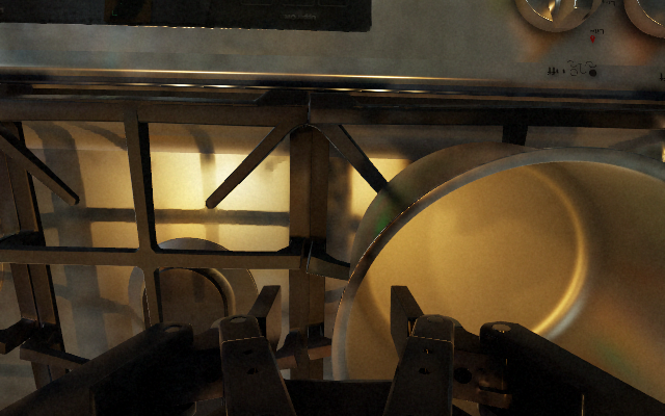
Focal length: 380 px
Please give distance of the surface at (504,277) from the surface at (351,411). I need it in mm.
208 mm
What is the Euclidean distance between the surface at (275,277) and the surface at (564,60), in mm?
272 mm
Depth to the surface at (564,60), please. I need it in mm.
240 mm
